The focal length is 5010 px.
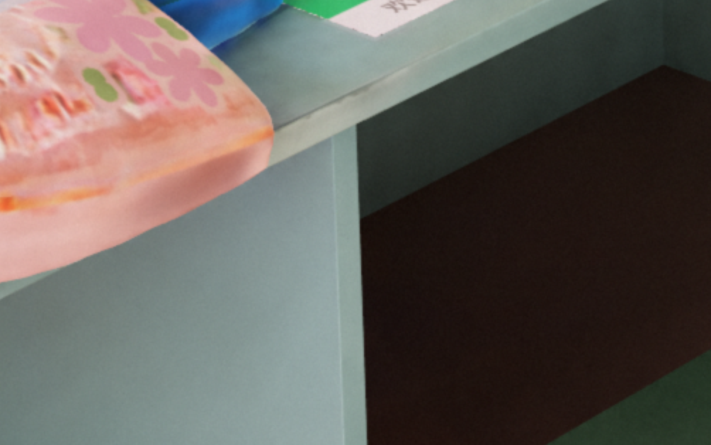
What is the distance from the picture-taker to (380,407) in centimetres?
330.9

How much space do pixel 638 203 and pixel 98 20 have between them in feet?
3.881

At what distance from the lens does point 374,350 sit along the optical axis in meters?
3.379

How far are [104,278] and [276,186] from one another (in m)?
0.168

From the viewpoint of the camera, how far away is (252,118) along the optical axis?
2.424 metres

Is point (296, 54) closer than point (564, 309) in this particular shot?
Yes

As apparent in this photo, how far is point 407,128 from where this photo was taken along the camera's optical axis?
11.686ft

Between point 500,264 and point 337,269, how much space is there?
3.041ft

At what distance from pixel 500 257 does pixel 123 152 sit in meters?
1.152

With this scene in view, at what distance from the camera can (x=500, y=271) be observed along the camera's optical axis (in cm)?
347.5

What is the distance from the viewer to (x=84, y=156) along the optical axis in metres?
2.345

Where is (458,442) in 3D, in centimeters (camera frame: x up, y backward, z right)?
(-14.3, -326.4, 6.7)

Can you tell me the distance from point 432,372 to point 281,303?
75.2cm

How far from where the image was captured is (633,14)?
3.719 metres

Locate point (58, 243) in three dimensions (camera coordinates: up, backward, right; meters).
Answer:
(-0.010, -2.338, -0.138)

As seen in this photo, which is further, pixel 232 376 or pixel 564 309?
pixel 564 309

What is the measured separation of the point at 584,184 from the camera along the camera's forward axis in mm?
3589

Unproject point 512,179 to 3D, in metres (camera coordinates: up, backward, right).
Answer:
(0.031, -3.601, 0.112)

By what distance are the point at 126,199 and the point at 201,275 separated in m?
0.285

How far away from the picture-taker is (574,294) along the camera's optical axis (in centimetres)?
344.2
